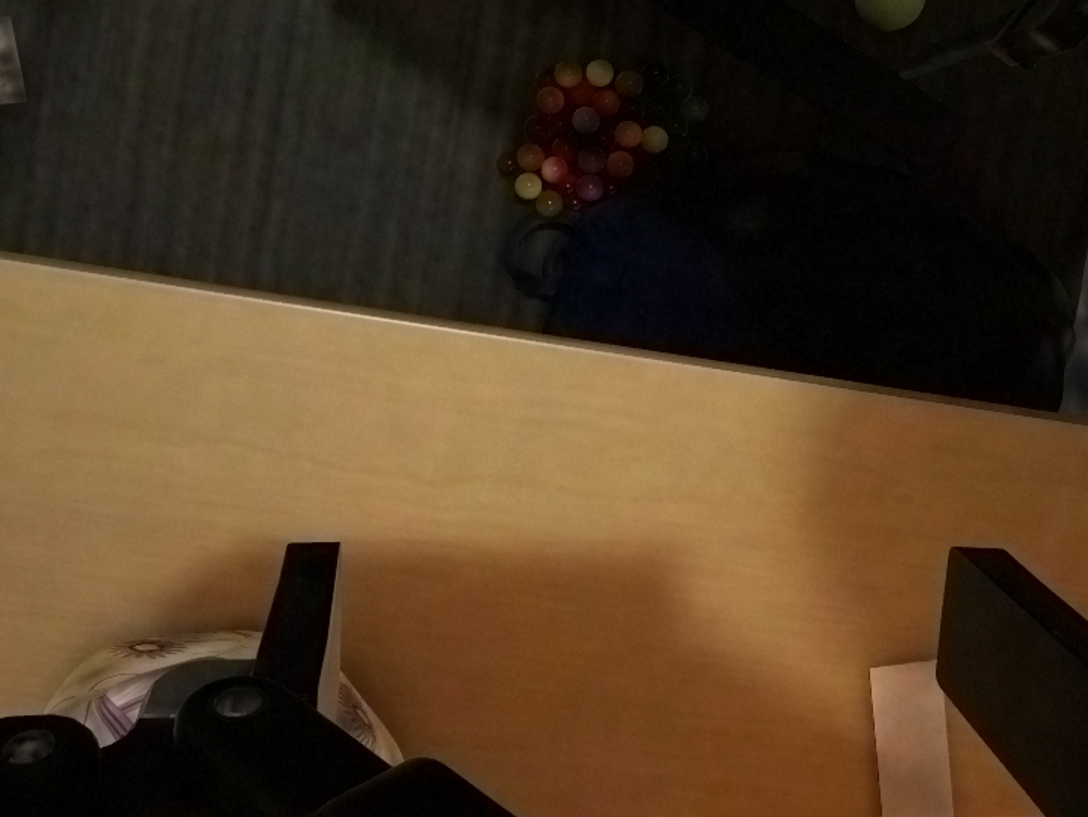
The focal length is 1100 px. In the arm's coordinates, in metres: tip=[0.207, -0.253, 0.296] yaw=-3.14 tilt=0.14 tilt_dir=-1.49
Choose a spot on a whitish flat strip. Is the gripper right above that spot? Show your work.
Whitish flat strip: at (926, 759)
Going straight down, the gripper lands at: (510, 352)
Error right in the image ≈ 0.163 m
Error up in the image ≈ -0.152 m
Image right, in the arm's axes = (cos(yaw), sin(yaw)) = (cos(-3.14), sin(-3.14)) = (-1.000, -0.002)
Image up, in the arm's axes = (-sin(yaw), cos(yaw)) = (0.002, -1.000)
Move = error right × image right + error up × image up = 0.163 × (-1.000, -0.002) + (-0.152) × (0.002, -1.000) = (-0.163, 0.152) m
New position = tip + move = (0.207, -0.253) + (-0.163, 0.152) = (0.044, -0.101) m
Length of the move = √((-0.163)² + 0.152²) = 0.223 m
Lined up (within 0.02 m)? 0.223 ≥ 0.02, so no
